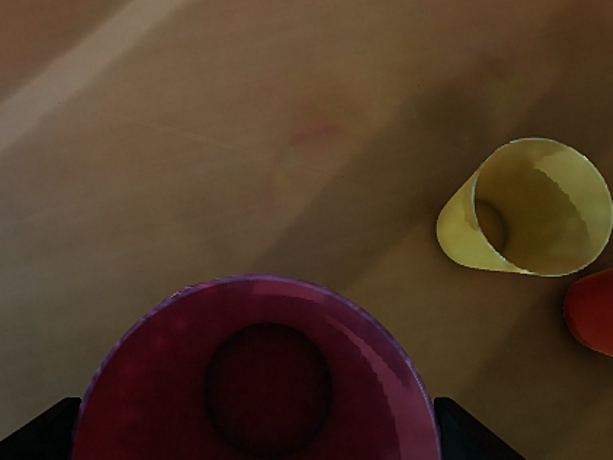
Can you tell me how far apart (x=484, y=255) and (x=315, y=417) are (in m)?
0.138

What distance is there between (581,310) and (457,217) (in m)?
0.110

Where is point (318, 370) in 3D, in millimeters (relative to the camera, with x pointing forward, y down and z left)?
(166, 56, -4)

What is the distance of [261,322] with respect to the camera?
16.5cm

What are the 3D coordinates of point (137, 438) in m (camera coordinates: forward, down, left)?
(0.107, 0.055, 0.045)

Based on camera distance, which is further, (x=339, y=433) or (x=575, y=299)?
(x=575, y=299)

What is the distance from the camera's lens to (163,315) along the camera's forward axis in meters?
0.092

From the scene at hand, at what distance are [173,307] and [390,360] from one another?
1.99 inches

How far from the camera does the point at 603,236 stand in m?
0.233

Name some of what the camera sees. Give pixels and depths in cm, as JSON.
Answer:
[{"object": "yellow plastic cup", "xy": [536, 203], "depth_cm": 28.2}]

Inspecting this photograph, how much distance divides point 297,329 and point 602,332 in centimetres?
20.9

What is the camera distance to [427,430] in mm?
90

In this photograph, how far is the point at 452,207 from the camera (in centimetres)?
27.0

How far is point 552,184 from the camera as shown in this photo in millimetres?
264

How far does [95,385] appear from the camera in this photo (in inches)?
3.32

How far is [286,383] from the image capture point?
0.164m

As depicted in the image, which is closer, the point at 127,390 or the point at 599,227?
the point at 127,390
